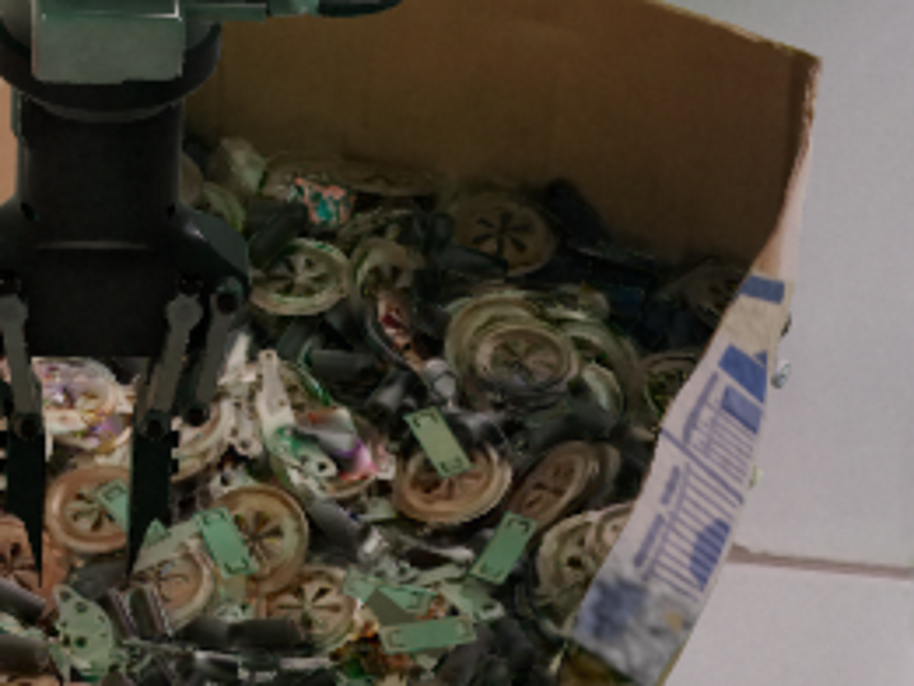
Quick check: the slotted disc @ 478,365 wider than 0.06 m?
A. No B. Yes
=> A
